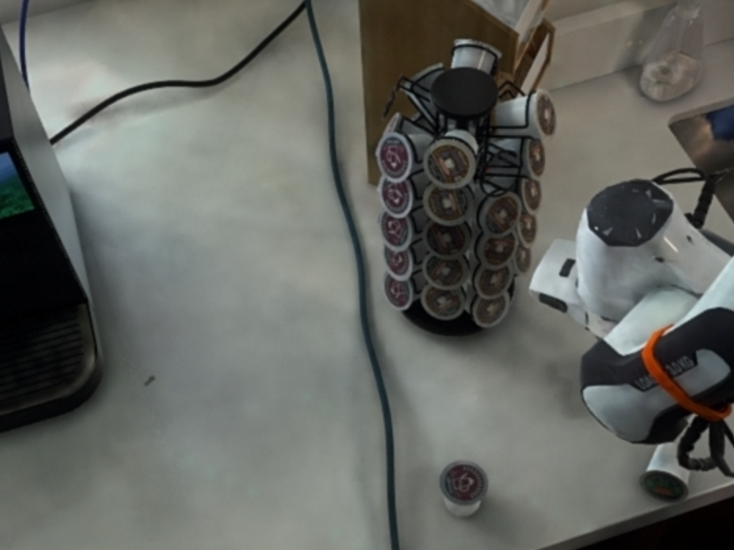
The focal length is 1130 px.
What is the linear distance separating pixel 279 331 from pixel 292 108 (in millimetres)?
362

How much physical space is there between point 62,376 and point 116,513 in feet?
0.56

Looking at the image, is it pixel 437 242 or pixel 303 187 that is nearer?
pixel 437 242

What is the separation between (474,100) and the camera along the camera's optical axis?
3.583ft

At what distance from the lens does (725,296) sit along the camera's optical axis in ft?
2.52

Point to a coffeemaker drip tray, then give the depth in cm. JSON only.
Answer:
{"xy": [17, 378], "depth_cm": 128.3}

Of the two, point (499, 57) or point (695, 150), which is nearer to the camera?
point (499, 57)

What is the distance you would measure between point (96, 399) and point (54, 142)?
0.41 metres

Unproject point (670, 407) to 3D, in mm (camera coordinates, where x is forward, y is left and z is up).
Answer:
(873, -230, -101)

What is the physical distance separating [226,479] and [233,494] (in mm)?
19

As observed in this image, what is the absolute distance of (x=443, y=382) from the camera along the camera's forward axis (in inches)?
51.42

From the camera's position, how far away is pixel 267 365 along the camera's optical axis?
1327mm

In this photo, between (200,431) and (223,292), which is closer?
(200,431)

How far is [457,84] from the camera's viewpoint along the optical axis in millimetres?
1104

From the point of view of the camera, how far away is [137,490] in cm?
124.2

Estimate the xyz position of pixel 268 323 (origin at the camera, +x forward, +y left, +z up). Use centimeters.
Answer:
(136.0, 11.8, -5.8)

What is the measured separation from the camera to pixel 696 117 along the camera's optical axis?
1.54 m

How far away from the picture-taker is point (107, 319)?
137.2 centimetres
